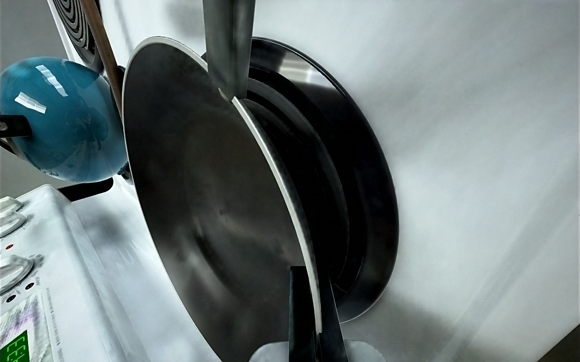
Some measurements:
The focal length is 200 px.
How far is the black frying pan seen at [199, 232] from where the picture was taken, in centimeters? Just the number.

19

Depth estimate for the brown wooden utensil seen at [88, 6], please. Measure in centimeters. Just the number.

20

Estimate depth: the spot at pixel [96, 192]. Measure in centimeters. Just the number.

78

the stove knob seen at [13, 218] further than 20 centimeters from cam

Yes

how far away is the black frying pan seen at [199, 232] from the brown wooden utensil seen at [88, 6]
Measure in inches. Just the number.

10

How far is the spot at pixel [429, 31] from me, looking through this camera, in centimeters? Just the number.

7

